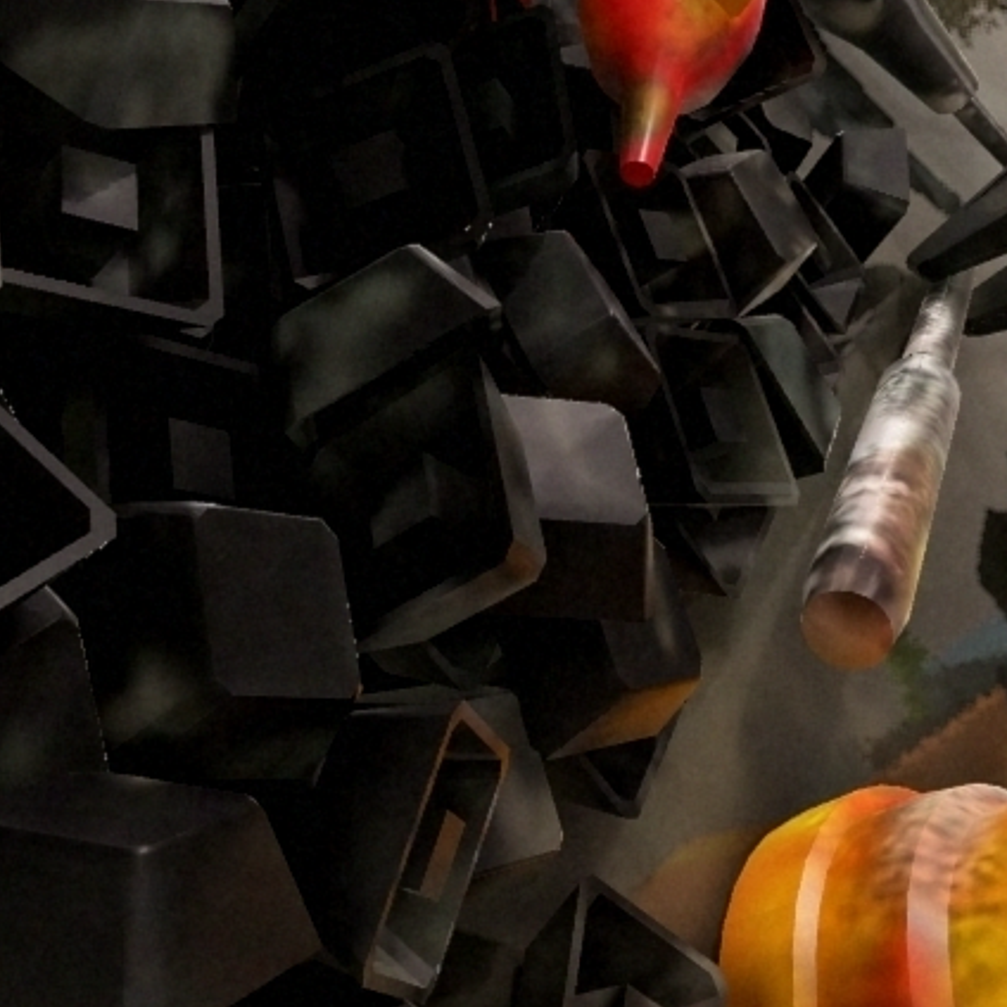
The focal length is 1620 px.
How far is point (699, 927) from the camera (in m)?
0.14
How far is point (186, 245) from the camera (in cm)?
11.3
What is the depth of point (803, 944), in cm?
13.7
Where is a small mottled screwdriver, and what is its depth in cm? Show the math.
Pixel: (910, 416)
Endpoints: (852, 453), (942, 475)
Apparent span = √((942 − 852)² + (475 − 453)²) = 93 px
True span ≈ 1.0 cm
Distance from the camera = focal length × true span / apparent span = 1620 × 1.0 / 93 = 17.4 cm
